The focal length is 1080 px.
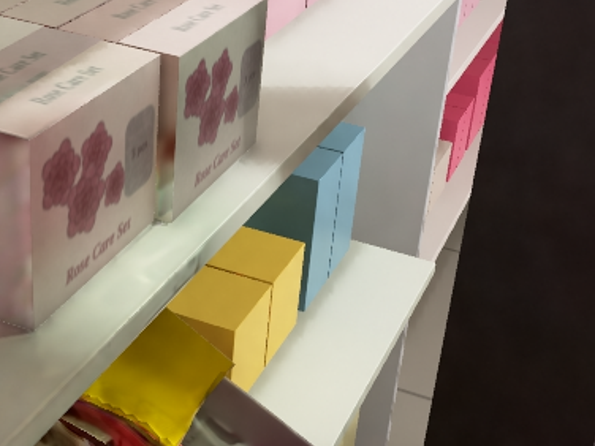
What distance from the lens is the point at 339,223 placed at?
143.9cm

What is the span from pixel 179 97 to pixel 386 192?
43.44 inches

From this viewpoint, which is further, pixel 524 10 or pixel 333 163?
pixel 333 163

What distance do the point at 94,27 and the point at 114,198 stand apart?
0.374ft

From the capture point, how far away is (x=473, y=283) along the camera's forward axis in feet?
2.806

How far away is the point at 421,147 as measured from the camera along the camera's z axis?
5.471ft

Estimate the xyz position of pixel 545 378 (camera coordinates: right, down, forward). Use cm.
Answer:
(19.0, 11.9, 84.0)

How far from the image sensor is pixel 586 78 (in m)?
0.736

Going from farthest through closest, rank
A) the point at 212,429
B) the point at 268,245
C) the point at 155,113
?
the point at 268,245 → the point at 212,429 → the point at 155,113

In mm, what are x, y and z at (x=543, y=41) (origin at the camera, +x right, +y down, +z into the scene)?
(170, -125, 748)

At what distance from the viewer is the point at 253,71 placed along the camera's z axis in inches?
29.54

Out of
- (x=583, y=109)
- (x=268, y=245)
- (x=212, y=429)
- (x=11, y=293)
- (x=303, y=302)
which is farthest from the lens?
(x=303, y=302)

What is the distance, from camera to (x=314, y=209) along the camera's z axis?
1308 mm

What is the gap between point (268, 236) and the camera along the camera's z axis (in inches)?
51.30

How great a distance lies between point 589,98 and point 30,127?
39.5cm

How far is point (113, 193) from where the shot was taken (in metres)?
0.615

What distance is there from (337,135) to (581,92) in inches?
26.93

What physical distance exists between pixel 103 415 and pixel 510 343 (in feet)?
1.058

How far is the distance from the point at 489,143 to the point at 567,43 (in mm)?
100

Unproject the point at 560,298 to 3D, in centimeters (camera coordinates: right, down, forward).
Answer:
(19.4, 5.5, 80.6)

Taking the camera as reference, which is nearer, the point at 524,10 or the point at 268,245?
the point at 524,10

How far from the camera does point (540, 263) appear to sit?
31.82 inches

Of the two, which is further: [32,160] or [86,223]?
[86,223]
